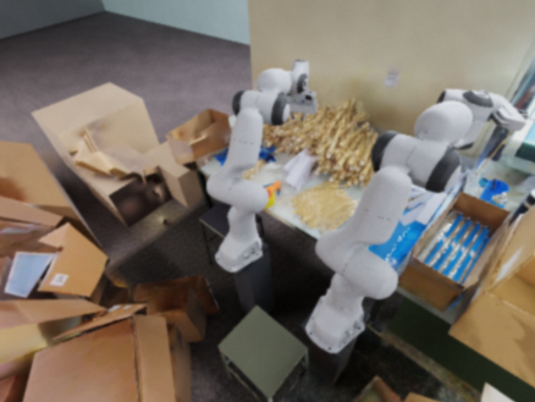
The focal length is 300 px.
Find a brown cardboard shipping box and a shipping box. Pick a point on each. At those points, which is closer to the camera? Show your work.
Brown cardboard shipping box: at (429, 288), depth ≈ 100.2 cm
Shipping box: at (188, 142), depth ≈ 167.0 cm
Comparison: 100.2 < 167.0
Closer to the camera: brown cardboard shipping box
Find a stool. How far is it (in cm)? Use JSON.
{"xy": [258, 356], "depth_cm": 118.6}
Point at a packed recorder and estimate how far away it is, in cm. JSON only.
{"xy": [450, 244], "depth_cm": 106.9}
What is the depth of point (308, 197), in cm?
155.9
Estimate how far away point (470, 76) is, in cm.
131.7
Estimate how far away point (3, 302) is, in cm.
135.6
